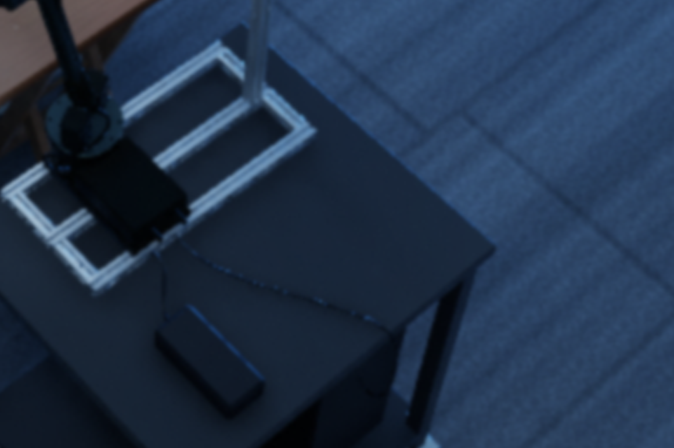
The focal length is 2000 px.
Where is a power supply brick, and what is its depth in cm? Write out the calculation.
Location: (191, 338)
Edge pixels: (168, 321), (249, 405)
Apparent size = √((249 - 168)² + (405 - 321)²) = 117 px
Real size ≈ 14.1 cm
Depth = focal length × real size / apparent size = 2000 × 14.1 / 117 = 241.0 cm
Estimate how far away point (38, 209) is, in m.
2.579
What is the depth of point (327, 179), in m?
2.624
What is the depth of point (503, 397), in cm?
315.4
